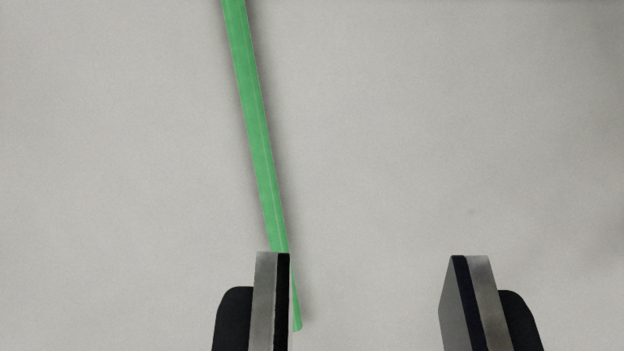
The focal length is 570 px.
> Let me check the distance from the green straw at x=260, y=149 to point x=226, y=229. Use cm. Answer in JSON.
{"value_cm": 4.4}
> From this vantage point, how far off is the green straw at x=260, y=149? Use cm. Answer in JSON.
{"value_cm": 21.4}
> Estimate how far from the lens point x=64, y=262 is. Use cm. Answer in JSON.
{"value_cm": 24.5}
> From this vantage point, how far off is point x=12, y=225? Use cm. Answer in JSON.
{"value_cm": 23.7}
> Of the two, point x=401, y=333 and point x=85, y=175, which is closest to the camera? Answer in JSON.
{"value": "point x=85, y=175"}
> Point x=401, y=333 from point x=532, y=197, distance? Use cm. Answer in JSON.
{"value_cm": 8.5}
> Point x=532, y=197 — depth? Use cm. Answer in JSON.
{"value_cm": 23.2}
